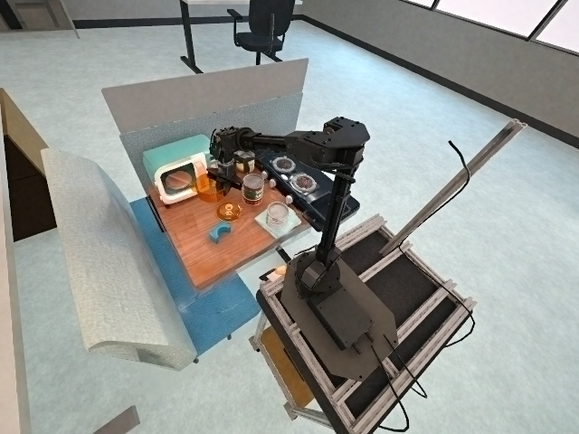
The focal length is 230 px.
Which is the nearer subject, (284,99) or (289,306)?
(289,306)

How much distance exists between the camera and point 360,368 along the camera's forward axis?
465 millimetres

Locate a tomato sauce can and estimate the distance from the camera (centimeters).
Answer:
[251, 193], 71.2 centimeters

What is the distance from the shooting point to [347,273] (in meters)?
0.591

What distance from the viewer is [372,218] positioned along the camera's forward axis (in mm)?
755

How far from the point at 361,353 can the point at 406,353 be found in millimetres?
155

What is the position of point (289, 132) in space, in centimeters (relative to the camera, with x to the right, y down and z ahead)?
(-0.7, -38.3, 102.1)

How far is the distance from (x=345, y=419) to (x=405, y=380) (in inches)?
5.95

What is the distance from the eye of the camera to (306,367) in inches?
19.67

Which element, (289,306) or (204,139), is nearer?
(289,306)

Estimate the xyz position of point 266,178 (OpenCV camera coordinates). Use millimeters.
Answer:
(-90, -146, 845)

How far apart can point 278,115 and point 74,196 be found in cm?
71.8

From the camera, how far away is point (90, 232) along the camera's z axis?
0.494 meters

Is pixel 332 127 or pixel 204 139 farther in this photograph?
pixel 204 139

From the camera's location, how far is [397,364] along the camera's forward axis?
0.541m

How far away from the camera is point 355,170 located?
1.032 ft

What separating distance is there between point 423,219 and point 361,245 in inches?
8.05

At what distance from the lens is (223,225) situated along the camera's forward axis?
2.147 ft
